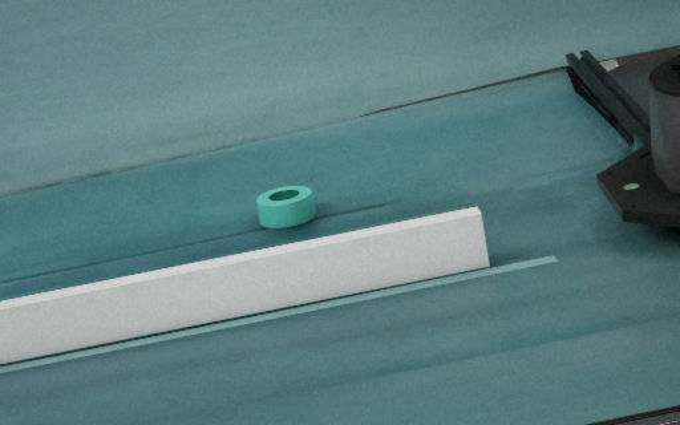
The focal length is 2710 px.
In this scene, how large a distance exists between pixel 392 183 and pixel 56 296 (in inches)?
13.85

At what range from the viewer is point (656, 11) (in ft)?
7.633

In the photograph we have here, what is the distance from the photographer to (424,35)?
2304mm

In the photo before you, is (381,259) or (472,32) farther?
(472,32)

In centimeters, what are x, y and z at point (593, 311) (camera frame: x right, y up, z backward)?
(16.6, -6.5, -178.5)

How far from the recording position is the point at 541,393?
1.668 m

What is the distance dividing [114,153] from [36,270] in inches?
9.05

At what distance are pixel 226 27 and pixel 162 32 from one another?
0.054 m

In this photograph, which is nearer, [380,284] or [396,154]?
[380,284]

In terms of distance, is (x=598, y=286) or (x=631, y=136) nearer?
(x=598, y=286)

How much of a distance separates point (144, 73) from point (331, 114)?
16.2 centimetres

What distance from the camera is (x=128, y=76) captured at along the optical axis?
2.266m

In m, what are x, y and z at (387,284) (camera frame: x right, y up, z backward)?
(0.033, -0.050, -1.889)

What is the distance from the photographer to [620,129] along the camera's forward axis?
2135 millimetres

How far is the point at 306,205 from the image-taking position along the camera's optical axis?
204.9 cm

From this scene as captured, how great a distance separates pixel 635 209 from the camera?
1866 millimetres

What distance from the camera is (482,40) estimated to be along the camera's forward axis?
231.3 centimetres
